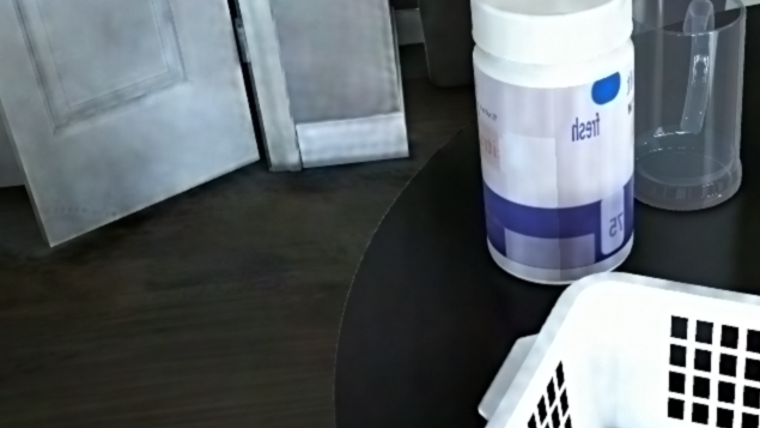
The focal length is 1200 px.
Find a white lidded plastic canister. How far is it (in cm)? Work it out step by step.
Location: (543, 215)
Opposite edges: (477, 122), (634, 116)
Span in pixels = √((634 - 477)² + (122 - 116)²) = 157 px
Real span ≈ 10.7 cm
Depth = focal length × real span / span in pixels = 1200 × 10.7 / 157 = 81.8 cm
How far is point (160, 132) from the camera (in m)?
2.300
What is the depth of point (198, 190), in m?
2.448
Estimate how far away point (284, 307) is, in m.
2.110
